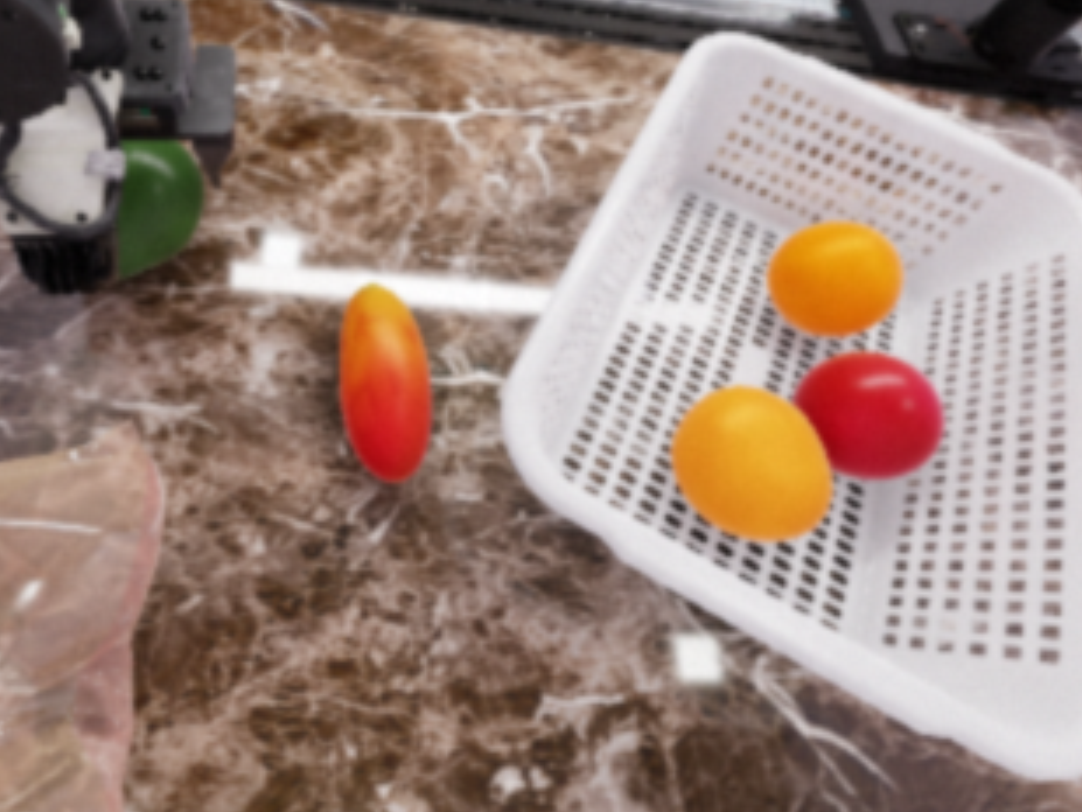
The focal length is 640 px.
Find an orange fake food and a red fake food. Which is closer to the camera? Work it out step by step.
Orange fake food: pixel (866, 281), depth ≈ 37.5 cm
Red fake food: pixel (859, 418), depth ≈ 33.9 cm
Depths: 33.9 < 37.5
Closer to the camera: red fake food
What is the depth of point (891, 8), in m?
0.626
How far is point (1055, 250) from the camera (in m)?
0.389
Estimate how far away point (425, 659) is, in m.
0.315
